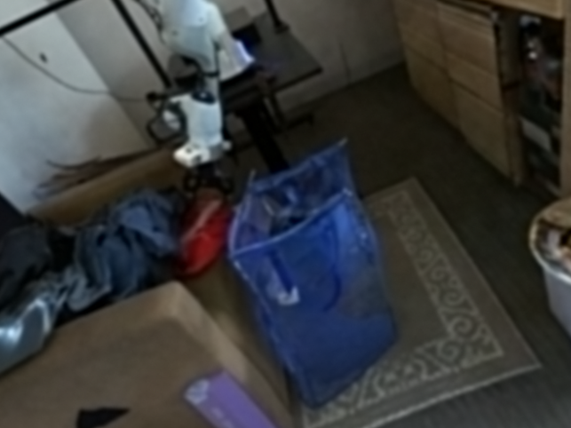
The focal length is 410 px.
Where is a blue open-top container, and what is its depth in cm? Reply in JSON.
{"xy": [303, 336], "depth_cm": 108.2}
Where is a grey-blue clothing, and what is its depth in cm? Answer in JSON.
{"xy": [36, 300], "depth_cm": 79.1}
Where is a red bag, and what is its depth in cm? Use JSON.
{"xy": [203, 230], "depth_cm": 128.0}
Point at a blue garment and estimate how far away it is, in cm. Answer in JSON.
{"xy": [144, 212], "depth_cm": 113.0}
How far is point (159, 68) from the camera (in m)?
1.692
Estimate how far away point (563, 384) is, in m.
1.086
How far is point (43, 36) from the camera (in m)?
2.171
